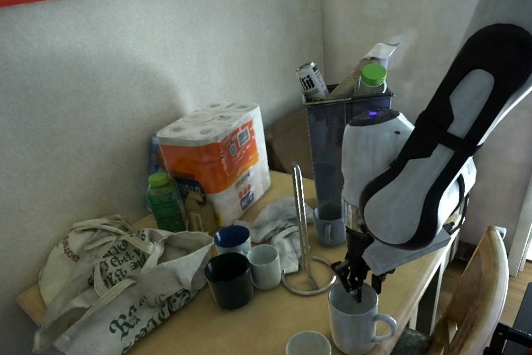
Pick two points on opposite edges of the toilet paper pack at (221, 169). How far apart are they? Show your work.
Actual size ≈ 39.8 cm
Edges: (203, 106), (237, 219)
Apparent size = √((237 - 203)² + (219 - 106)²) = 118 px
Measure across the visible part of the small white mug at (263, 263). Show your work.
Actual size ≈ 10.9 cm
Edges: (258, 245), (272, 288)
Apparent size = √((272 - 258)² + (288 - 245)²) = 45 px
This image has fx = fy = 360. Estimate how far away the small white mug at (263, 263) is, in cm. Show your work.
Depth = focal length · actual size / apparent size = 360 · 10.9 / 45 = 87.2 cm
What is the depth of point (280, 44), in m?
1.609
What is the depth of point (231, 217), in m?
1.129
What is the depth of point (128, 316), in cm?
79.5
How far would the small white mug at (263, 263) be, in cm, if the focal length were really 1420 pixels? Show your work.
Depth = focal length · actual size / apparent size = 1420 · 10.9 / 45 = 344.0 cm
